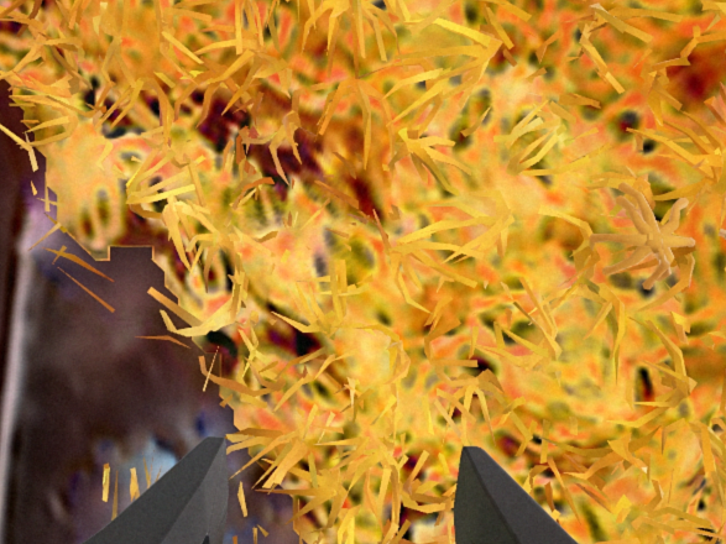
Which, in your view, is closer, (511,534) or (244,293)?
(511,534)

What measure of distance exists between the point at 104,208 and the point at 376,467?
0.352 ft

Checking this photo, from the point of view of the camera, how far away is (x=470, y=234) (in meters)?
0.170

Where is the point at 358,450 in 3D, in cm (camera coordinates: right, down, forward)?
(-0.1, 4.5, 17.9)

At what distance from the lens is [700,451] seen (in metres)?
0.170

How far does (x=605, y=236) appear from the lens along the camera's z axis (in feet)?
0.503

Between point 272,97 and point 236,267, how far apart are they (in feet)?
0.157

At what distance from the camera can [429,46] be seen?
0.163m

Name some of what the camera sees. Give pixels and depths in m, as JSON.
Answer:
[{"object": "tan-yellow floret", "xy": [647, 239], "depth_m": 0.142}]

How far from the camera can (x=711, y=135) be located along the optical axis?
159 millimetres

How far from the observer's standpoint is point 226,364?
19.8 centimetres

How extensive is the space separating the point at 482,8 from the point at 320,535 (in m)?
0.138

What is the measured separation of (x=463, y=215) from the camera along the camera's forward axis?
17.1cm

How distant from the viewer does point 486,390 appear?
0.174 metres

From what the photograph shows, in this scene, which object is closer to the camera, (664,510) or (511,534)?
(511,534)

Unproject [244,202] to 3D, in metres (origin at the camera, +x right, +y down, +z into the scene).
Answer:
(-0.034, -0.020, 0.205)

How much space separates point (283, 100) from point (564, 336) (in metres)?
0.095

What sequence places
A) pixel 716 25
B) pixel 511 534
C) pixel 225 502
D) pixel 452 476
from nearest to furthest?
pixel 511 534 → pixel 225 502 → pixel 716 25 → pixel 452 476
